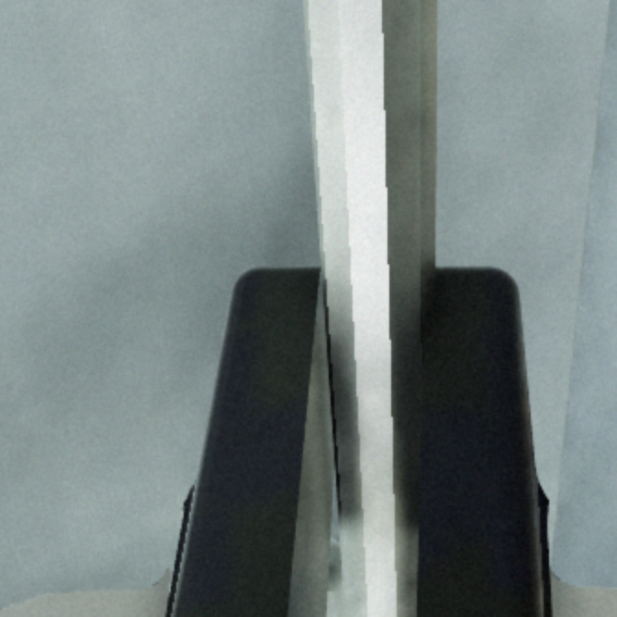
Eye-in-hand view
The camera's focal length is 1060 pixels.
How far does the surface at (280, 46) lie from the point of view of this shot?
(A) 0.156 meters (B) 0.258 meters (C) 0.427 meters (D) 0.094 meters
D
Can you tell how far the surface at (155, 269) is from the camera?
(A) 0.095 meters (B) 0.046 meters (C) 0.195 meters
A
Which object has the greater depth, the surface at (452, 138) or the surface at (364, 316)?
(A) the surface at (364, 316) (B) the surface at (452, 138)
B
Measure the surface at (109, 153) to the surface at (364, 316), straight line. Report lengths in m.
0.028 meters.
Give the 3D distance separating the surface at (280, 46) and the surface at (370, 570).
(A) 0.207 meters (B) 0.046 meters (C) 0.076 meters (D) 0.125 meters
B
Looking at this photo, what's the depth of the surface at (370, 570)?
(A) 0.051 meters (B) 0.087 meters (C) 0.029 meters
B
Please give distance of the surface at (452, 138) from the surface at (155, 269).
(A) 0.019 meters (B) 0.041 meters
B
